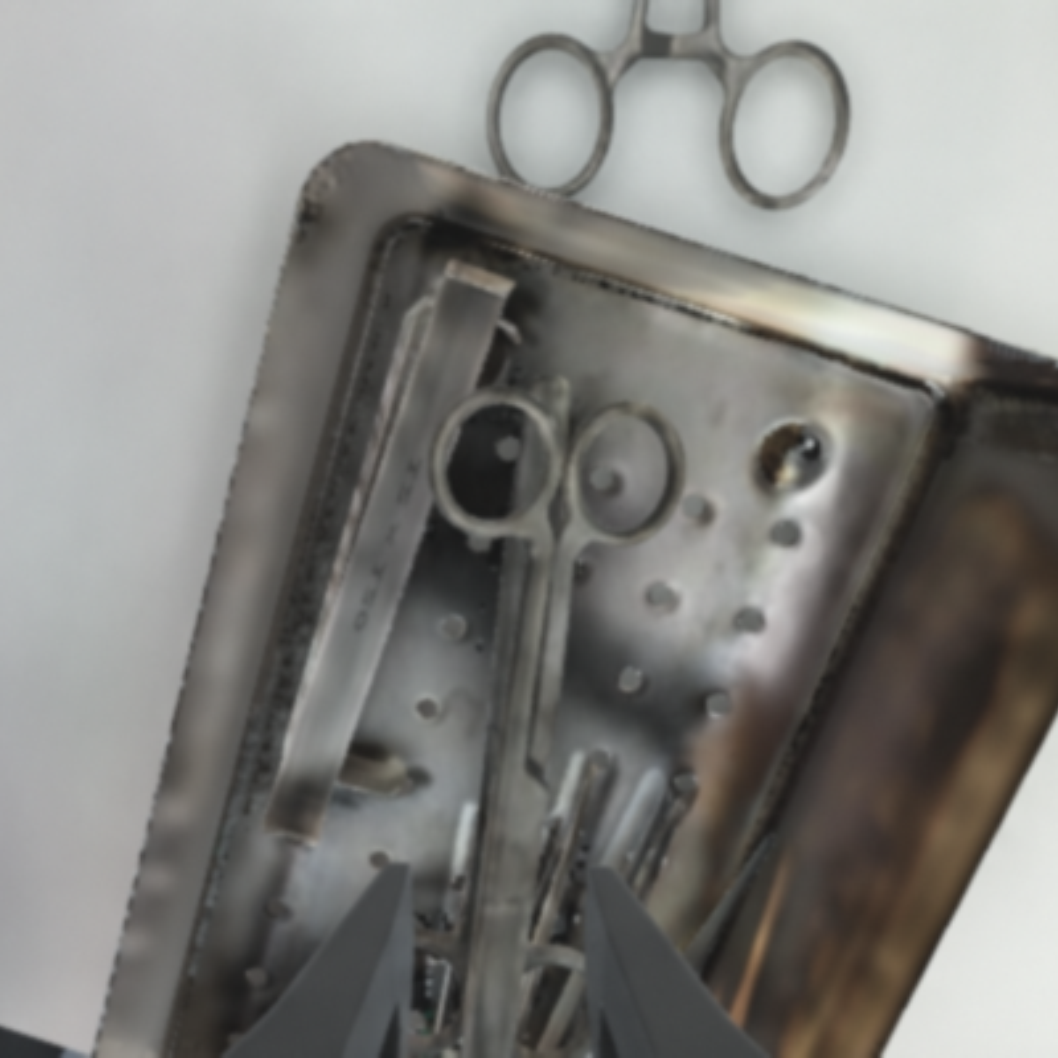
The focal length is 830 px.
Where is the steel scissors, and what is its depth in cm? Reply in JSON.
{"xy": [546, 651], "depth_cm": 16.4}
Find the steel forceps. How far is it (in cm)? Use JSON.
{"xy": [683, 48], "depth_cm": 15.1}
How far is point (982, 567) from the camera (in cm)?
14.2
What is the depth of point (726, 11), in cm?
15.3
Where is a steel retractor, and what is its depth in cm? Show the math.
Pixel: (350, 670)
Edges: (283, 835), (482, 269)
Apparent span = √((482 - 283)² + (835 - 269)²) = 600 px
Physical span ≈ 11.7 cm
Distance from the camera = focal length × physical span / apparent span = 830 × 11.7 / 600 = 16.2 cm
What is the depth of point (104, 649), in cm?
18.5
